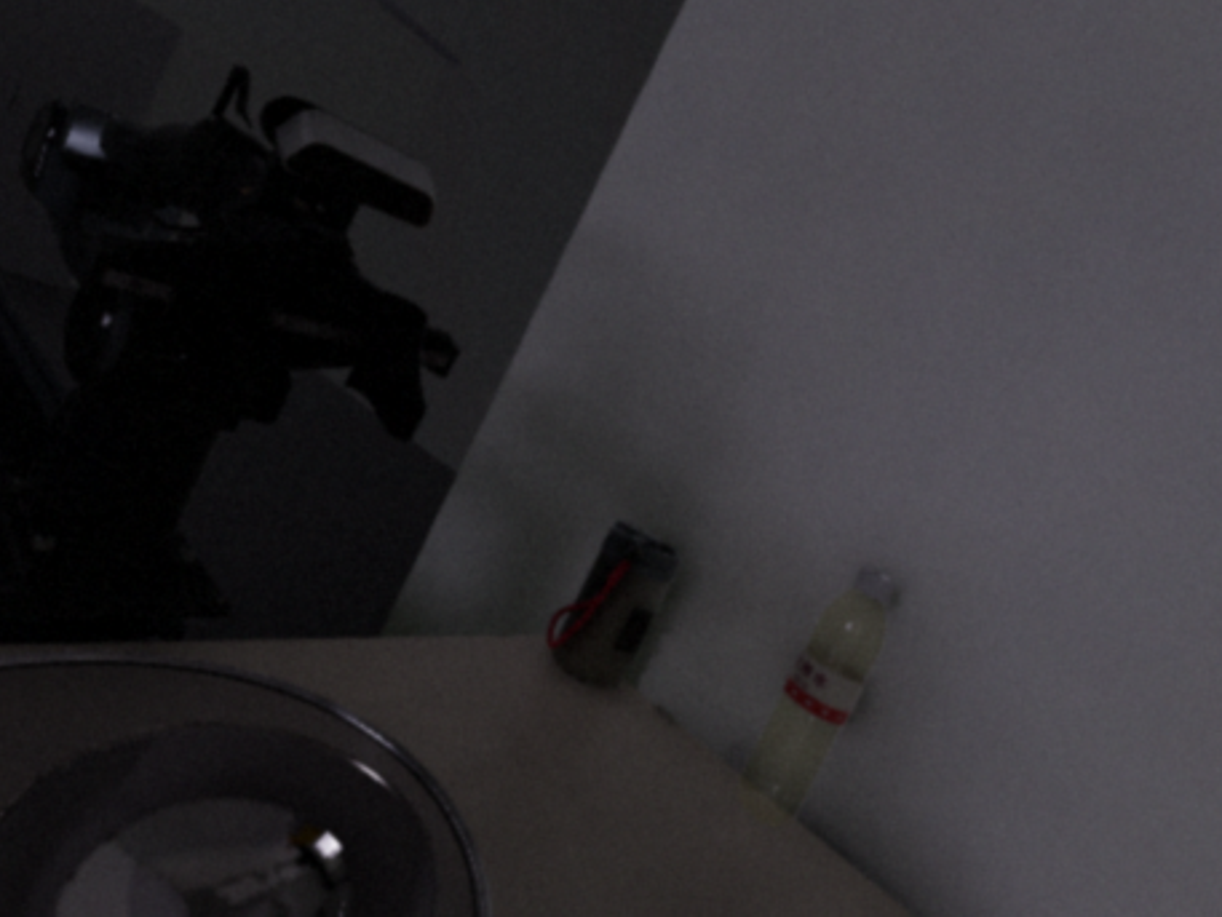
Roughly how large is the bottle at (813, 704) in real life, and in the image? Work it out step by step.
Actual size: about 22.2 cm
Edges: (756, 820), (879, 575)
Size in pixels = sqrt((879 - 756)^2 + (820 - 575)^2) = 274 px
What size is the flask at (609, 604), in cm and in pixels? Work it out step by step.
Actual size: about 15.1 cm
Edges: (573, 676), (647, 532)
Size in pixels = sqrt((647 - 573)^2 + (676 - 532)^2) = 162 px
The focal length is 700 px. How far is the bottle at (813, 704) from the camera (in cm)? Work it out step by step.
Depth = focal length * actual size / size in pixels = 700 * 22.2 / 274 = 56.7 cm
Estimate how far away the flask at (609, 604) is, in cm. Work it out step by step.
Depth = focal length * actual size / size in pixels = 700 * 15.1 / 162 = 65.2 cm
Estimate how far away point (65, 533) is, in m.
0.386
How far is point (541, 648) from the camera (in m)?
0.689
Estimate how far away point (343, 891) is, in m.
0.276
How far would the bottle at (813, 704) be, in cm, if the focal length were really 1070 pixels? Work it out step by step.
Depth = focal length * actual size / size in pixels = 1070 * 22.2 / 274 = 86.7 cm
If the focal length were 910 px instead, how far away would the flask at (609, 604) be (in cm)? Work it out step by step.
Depth = focal length * actual size / size in pixels = 910 * 15.1 / 162 = 84.8 cm
